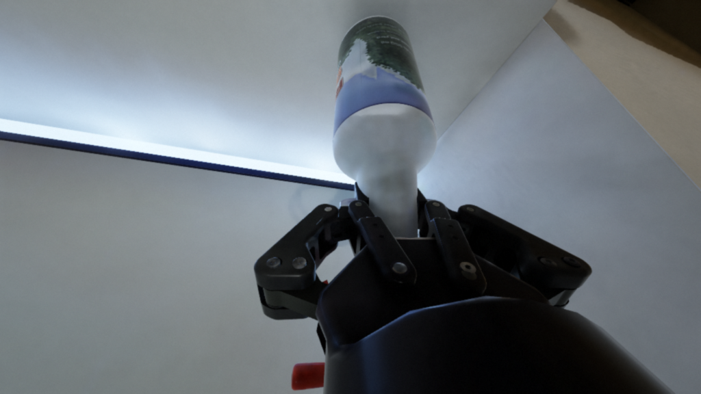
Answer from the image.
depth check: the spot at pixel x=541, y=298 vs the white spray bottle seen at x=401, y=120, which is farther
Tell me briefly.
Looks like the white spray bottle seen at x=401, y=120.
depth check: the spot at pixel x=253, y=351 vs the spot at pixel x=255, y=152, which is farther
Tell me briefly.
Looks like the spot at pixel x=255, y=152.
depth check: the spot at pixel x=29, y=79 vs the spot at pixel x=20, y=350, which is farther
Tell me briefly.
Looks like the spot at pixel x=29, y=79.
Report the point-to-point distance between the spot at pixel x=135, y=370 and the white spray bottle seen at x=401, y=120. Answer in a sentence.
They're about 18 inches apart.
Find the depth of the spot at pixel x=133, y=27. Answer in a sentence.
The depth is 10 inches.
